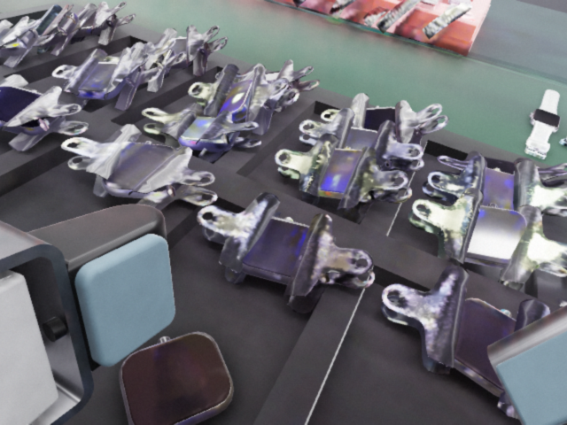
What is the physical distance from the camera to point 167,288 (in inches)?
3.33

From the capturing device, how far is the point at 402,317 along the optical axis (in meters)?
0.222

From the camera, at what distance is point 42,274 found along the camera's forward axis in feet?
0.225

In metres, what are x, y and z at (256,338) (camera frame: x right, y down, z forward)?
(-0.014, 0.064, 0.208)

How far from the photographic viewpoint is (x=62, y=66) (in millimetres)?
360

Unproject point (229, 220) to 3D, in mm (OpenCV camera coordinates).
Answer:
(-32, 4, 238)

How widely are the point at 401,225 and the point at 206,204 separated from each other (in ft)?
0.457

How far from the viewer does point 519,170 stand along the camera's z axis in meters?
0.288

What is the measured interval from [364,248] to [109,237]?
0.631 feet

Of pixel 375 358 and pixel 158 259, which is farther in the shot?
pixel 375 358

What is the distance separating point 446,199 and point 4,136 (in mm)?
331

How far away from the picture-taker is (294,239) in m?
0.232

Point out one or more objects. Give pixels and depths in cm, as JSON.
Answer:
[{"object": "clamped watch case", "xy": [132, 162], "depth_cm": 25.8}]

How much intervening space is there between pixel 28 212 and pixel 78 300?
0.717 ft

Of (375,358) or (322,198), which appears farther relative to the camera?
(322,198)

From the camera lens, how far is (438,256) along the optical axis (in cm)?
26.5

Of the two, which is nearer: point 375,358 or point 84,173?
point 375,358

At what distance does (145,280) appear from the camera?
0.079 m
